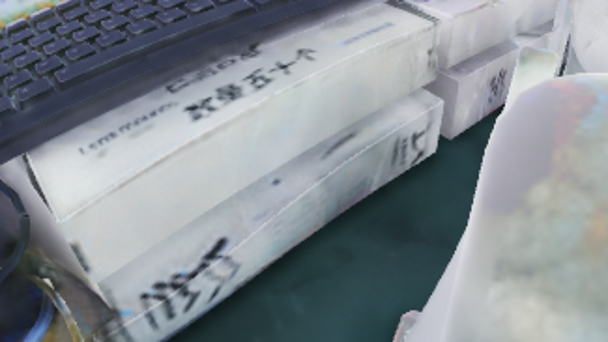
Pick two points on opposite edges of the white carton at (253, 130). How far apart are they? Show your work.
Real span ~ 6.3 cm
Edges: (219, 63), (273, 169)
Span in pixels = sqrt((273 - 219)**2 + (169 - 63)**2) = 119 px
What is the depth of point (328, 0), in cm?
29.1
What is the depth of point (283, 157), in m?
0.260
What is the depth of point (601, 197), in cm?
7.6
